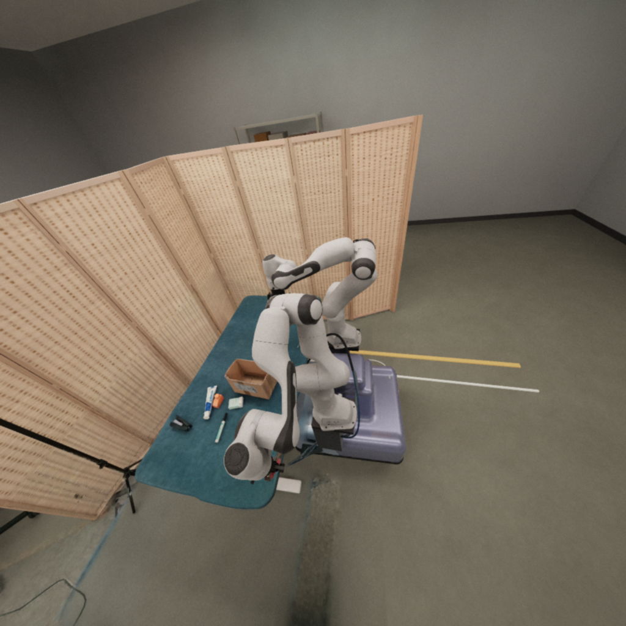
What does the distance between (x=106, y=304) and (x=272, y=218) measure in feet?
4.442

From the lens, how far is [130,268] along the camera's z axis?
157.8 centimetres

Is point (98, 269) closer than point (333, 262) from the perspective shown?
No

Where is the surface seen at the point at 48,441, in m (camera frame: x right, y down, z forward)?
(-1.321, 0.643, 1.143)

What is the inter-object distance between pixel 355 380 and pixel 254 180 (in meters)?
1.694

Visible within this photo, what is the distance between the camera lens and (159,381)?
1917 millimetres

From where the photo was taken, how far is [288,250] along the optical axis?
85.59 inches

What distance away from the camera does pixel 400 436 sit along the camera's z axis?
1.382 m

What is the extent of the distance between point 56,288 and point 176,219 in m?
0.935

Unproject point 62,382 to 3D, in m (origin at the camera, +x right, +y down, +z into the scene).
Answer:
(-1.479, 0.413, 1.352)

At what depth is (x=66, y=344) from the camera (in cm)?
133.8

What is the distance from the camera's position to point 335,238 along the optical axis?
6.618 feet

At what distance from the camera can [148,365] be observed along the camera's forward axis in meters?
1.804

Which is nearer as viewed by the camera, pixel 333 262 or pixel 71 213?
pixel 333 262

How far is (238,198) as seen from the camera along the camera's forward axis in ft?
6.358

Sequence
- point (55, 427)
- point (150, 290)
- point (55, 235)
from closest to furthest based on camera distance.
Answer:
point (55, 235) → point (55, 427) → point (150, 290)

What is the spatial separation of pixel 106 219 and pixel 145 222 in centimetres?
23.4
